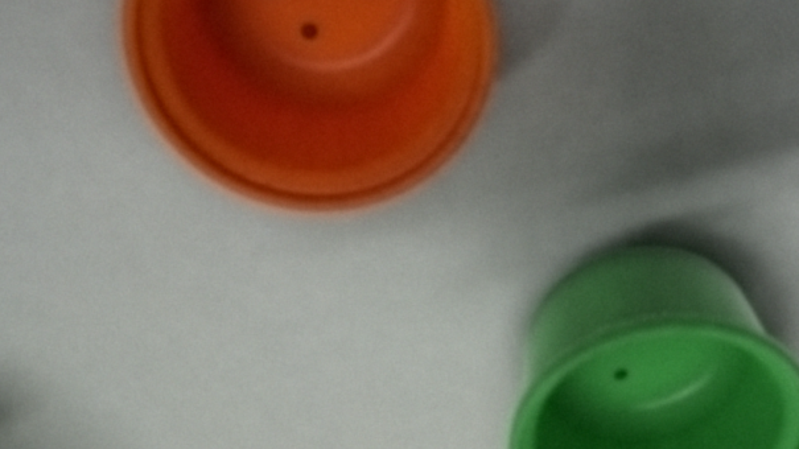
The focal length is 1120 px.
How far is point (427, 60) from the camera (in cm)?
18.7
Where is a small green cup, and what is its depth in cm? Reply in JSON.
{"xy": [631, 365], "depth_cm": 23.7}
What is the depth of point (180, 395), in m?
0.242
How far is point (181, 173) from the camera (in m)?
0.209
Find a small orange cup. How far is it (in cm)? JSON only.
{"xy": [367, 28], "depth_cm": 19.0}
